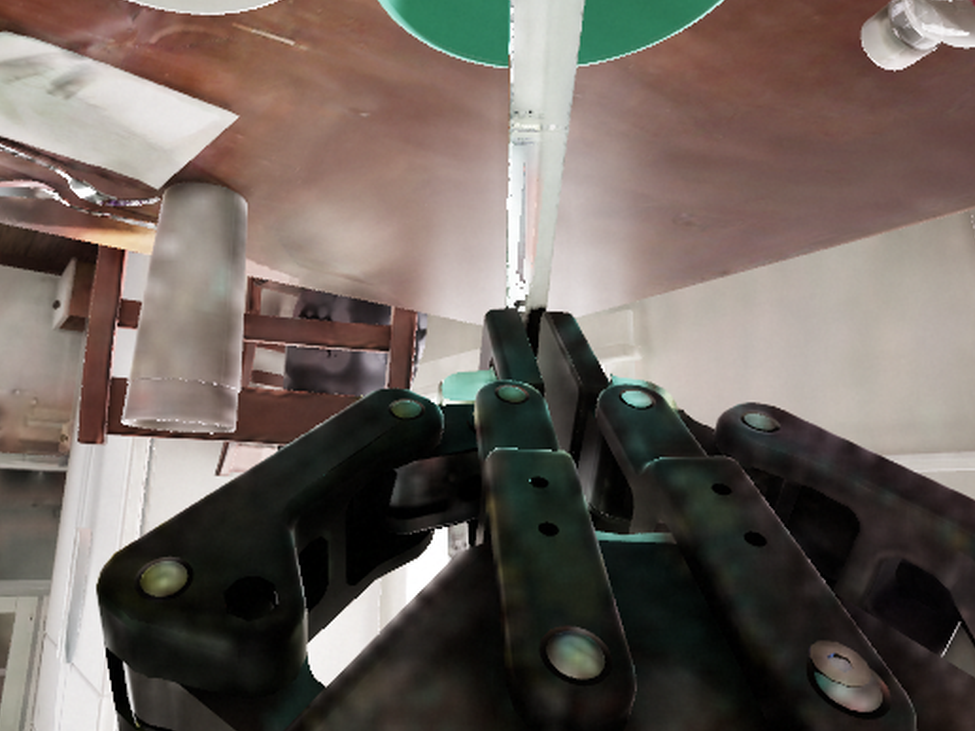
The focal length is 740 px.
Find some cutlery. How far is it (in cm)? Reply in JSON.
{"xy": [104, 199], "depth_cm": 60.9}
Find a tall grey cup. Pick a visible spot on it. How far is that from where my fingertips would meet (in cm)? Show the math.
Where the fingertips would meet: pixel (522, 347), depth ~ 17.0 cm
Tall grey cup: pixel (188, 267), depth ~ 59.0 cm
Forward = object depth - fingertip depth = 59.0 - 17.0 = 42.0 cm
Right of the fingertips ~ -19.4 cm
Down from the fingertips ~ -5.1 cm
Straight-line distance = sqrt(forward**2 + right**2 + down**2) = sqrt(42.0**2 + (-19.4)**2 + (-5.1)**2) = 46.5 cm
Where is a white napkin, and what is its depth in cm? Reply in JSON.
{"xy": [48, 99], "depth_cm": 49.5}
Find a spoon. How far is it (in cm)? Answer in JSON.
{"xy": [36, 191], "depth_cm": 64.1}
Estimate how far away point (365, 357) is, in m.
1.845
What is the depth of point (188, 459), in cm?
200.2
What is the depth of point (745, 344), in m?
1.396
